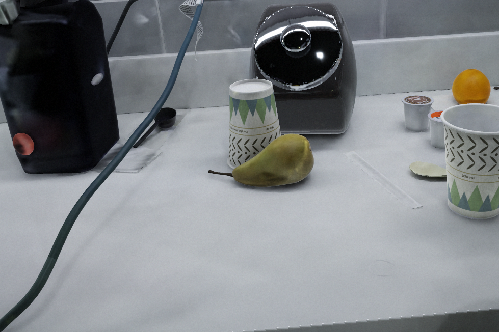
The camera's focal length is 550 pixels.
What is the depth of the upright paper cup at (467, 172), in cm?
64.6
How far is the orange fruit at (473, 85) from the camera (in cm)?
89.7
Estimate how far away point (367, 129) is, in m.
0.886
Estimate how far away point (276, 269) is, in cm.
56.4
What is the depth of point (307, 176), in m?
0.747
